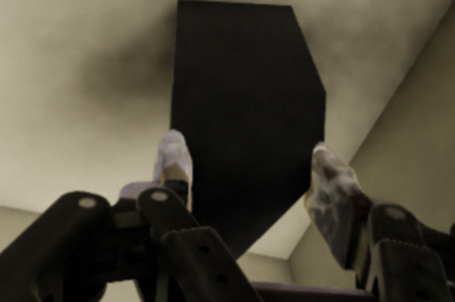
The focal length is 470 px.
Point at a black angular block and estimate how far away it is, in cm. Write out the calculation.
Pixel: (224, 96)
Endpoints: (169, 127), (324, 136)
Size in pixels = √((324 − 169)² + (136 − 127)²) = 155 px
Actual size ≈ 5.6 cm
Depth = focal length × actual size ÷ size in pixels = 470 × 5.6 ÷ 155 = 17.0 cm
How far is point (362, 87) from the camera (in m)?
0.264
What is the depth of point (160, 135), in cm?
28.5
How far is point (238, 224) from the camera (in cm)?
15.6
